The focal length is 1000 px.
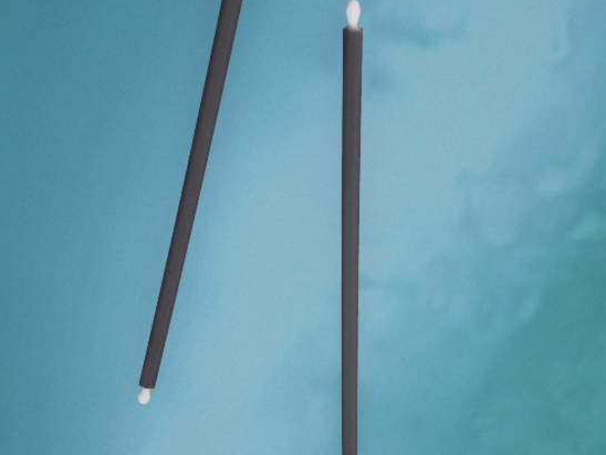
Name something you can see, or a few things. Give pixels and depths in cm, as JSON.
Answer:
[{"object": "thin dark rod", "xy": [348, 312], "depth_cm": 12.3}]

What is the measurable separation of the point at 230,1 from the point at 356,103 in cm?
1.7

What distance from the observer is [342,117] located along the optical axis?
4.39 inches

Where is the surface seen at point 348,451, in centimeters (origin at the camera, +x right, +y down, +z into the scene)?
(0.6, 3.0, 13.4)

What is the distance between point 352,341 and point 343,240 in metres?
0.015

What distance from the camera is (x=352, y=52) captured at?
0.352 feet

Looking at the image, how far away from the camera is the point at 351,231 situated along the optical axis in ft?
0.387

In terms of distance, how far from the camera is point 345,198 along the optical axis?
116mm

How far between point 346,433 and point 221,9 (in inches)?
2.32

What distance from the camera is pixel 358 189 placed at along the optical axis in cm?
11.6

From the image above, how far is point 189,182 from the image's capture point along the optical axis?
11.5 cm

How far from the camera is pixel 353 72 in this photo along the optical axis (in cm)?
10.9

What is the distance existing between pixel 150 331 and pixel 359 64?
4.3 cm

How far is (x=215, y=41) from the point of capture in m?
0.108

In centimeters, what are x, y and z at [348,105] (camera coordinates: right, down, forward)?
(0.5, -1.3, 11.0)
